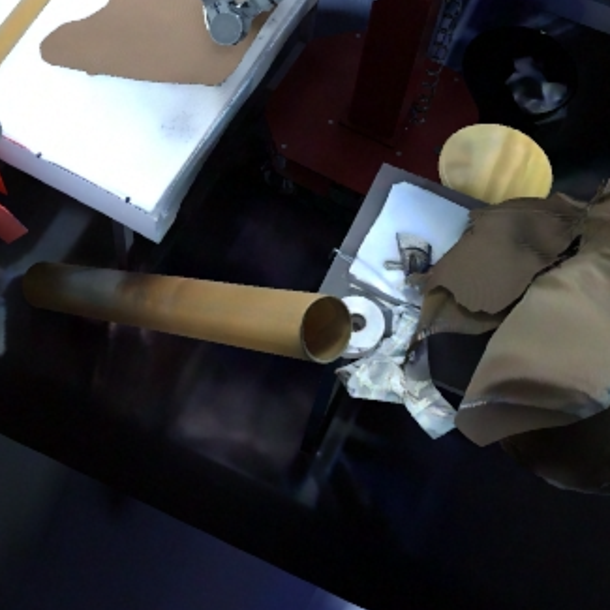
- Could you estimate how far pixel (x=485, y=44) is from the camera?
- roughly 10.6 feet
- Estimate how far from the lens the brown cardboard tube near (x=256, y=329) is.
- roughly 6.6 feet
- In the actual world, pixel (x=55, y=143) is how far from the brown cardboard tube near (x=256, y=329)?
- roughly 2.0 feet
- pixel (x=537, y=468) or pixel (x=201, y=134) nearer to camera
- pixel (x=537, y=468)
